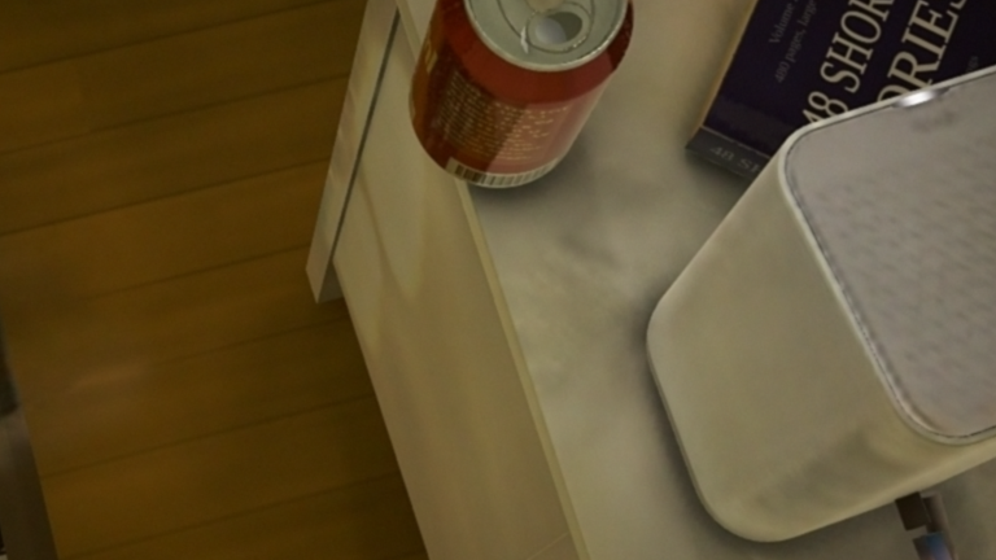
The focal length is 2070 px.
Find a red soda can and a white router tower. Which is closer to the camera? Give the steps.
Red soda can: at (516, 42), depth ≈ 66.3 cm
White router tower: at (921, 266), depth ≈ 57.8 cm
Depths: 57.8 < 66.3
Answer: white router tower
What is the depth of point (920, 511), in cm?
72.9
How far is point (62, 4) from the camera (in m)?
1.462
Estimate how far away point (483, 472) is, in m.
1.033
